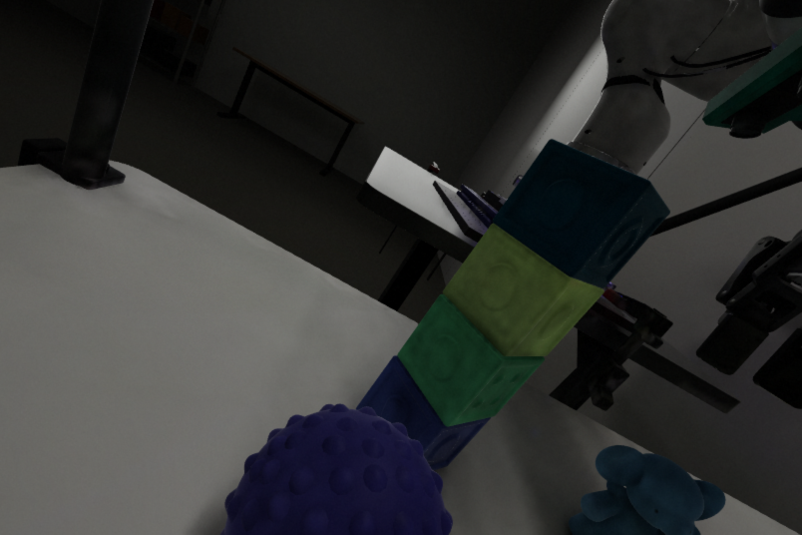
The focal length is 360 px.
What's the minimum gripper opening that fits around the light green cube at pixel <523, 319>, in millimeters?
52
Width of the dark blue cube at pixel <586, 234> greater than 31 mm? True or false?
True
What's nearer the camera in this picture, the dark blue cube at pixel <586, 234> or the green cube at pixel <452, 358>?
dark blue cube
